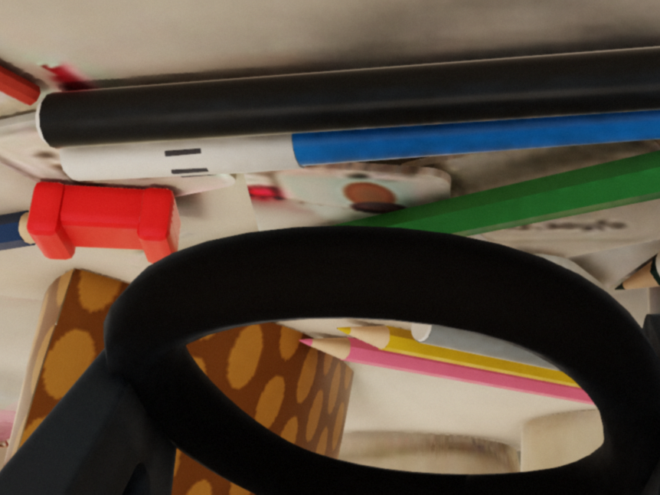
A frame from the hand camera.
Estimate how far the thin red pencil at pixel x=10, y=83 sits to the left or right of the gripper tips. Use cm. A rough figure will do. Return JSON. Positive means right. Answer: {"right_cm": -6}
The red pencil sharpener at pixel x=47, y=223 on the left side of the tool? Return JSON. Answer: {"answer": true}
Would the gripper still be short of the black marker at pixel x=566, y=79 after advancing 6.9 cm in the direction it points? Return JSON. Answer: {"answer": false}
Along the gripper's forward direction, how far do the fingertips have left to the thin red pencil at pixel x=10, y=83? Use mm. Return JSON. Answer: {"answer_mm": 50}
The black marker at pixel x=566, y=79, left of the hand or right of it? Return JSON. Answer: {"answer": "right"}
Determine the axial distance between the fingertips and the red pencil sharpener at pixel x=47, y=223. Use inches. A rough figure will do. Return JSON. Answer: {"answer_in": 2}
